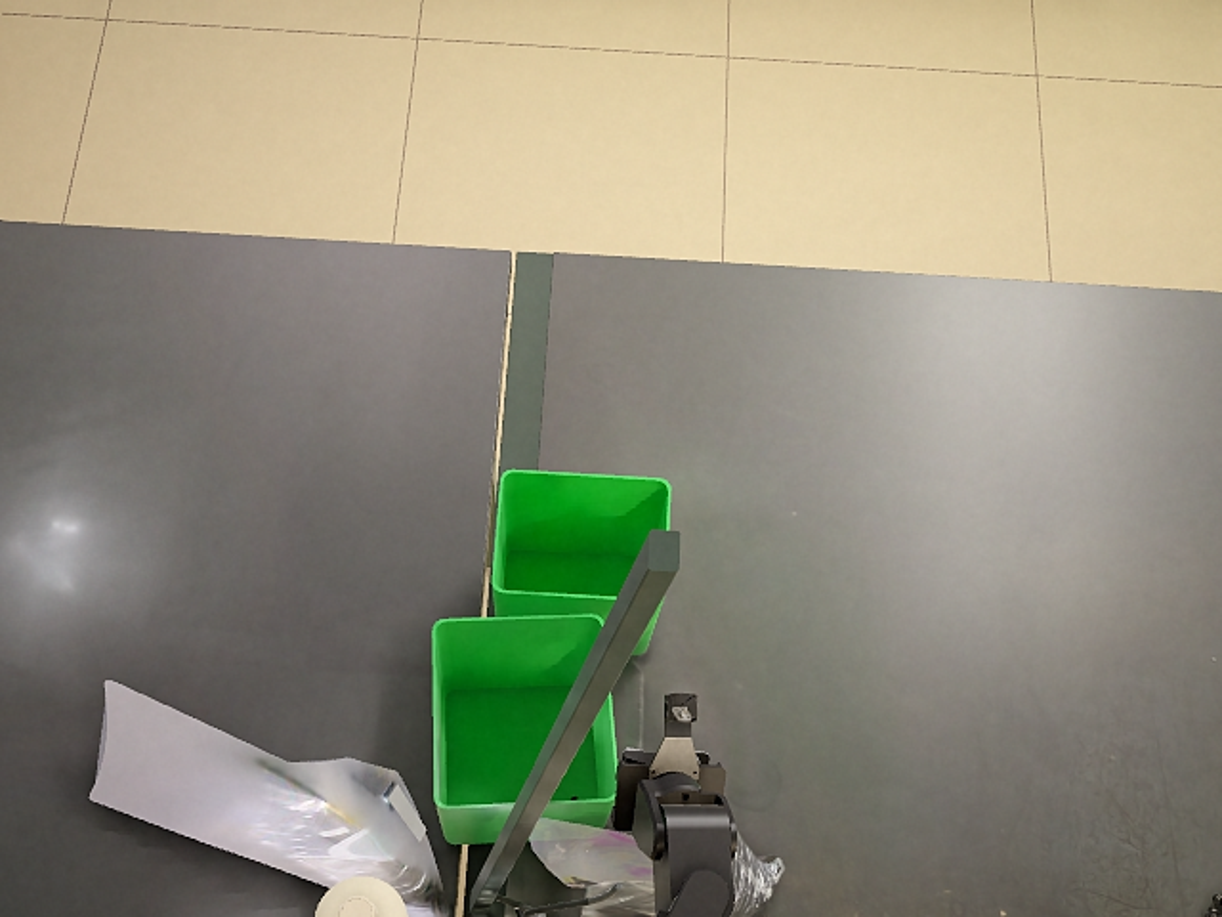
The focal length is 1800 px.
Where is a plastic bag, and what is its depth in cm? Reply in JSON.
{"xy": [350, 812], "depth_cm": 195.5}
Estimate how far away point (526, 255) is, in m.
2.373
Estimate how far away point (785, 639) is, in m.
2.148
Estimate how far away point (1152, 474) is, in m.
2.260
